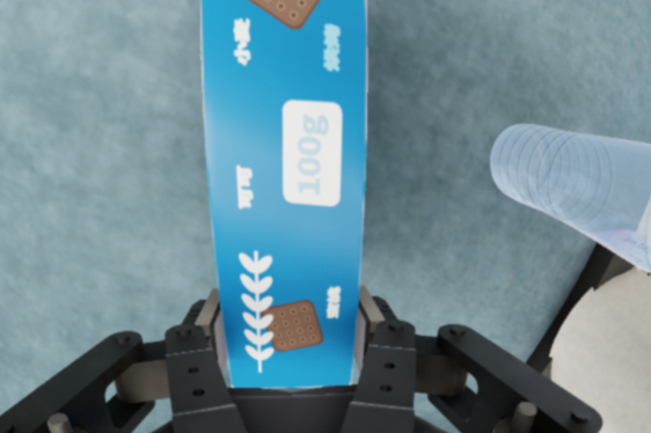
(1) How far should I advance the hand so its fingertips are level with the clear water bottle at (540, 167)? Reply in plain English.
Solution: The gripper's remaining advance to be level with the clear water bottle is 4.5 centimetres.
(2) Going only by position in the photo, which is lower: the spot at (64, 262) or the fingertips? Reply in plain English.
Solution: The fingertips are lower in the photo.
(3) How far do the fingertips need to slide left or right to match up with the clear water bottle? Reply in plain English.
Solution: I need to move sideways to line up with the clear water bottle, and the move is 14.4 centimetres right.
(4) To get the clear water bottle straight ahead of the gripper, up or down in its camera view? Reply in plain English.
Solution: Judging by the wrist camera, the tool tip reaches alignment with the clear water bottle by moving up.
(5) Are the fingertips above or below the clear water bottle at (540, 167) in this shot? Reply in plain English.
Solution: In the shot, the fingertips are below the clear water bottle at (540, 167).
